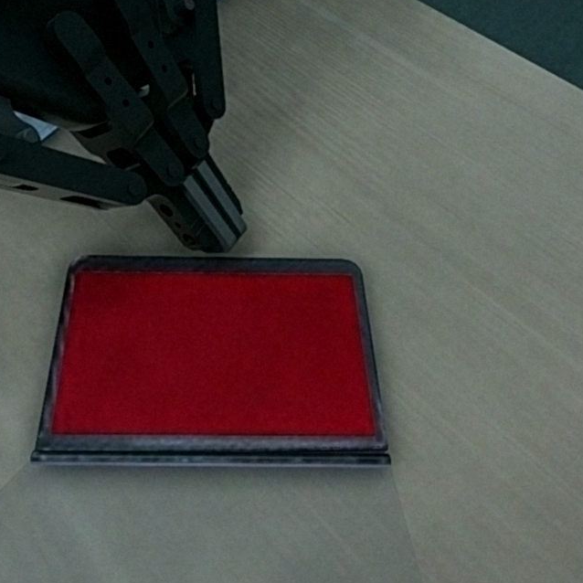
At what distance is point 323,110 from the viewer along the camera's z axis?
298 mm

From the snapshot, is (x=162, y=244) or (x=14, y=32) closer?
(x=14, y=32)

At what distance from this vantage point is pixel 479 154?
0.29m

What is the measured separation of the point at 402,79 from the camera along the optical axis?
0.32m

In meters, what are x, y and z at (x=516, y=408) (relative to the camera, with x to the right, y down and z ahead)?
(0.085, 0.045, 0.222)

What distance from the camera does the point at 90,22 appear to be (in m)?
0.17

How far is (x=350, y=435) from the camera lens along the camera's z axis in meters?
0.20

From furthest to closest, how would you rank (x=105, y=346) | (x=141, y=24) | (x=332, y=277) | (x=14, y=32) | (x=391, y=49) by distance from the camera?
(x=391, y=49) > (x=332, y=277) > (x=105, y=346) > (x=141, y=24) > (x=14, y=32)

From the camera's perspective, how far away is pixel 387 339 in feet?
0.75

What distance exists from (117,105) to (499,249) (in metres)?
0.18

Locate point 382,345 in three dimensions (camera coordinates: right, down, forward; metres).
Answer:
(0.036, 0.022, 0.227)

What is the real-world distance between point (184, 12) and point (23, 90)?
7.7cm

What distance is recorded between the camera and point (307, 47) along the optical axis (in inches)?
12.83

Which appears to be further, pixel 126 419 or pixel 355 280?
pixel 355 280

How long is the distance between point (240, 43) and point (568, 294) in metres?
0.23

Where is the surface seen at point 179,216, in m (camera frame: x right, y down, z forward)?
(-0.044, -0.030, 0.207)

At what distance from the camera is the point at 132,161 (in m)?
0.20

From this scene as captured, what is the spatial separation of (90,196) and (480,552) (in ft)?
0.58

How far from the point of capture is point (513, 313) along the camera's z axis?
244 millimetres

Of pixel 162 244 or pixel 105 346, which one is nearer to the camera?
pixel 105 346

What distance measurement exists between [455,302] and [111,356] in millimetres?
147

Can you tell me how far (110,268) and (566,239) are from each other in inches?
8.30

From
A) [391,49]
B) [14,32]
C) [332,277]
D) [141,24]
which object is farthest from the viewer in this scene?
[391,49]
